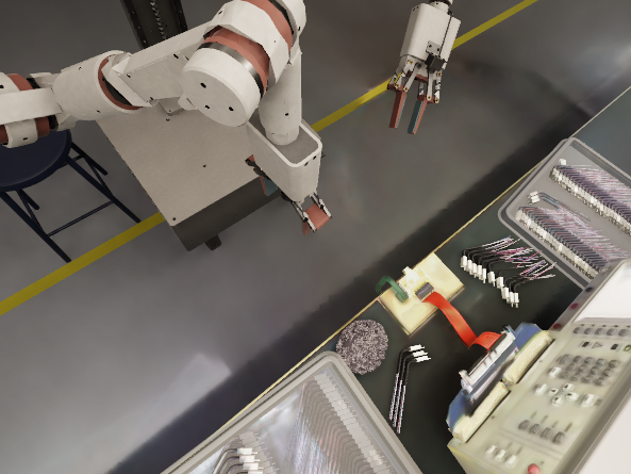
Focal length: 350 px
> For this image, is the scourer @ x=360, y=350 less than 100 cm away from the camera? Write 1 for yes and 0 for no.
1
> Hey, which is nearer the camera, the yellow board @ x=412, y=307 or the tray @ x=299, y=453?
tray
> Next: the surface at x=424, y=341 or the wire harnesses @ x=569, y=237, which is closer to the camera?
surface at x=424, y=341
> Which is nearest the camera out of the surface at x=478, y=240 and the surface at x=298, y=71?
surface at x=298, y=71
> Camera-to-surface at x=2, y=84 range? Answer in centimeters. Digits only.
37.8
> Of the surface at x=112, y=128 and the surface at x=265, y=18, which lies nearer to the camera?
surface at x=265, y=18
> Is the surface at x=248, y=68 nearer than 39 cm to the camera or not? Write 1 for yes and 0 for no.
1
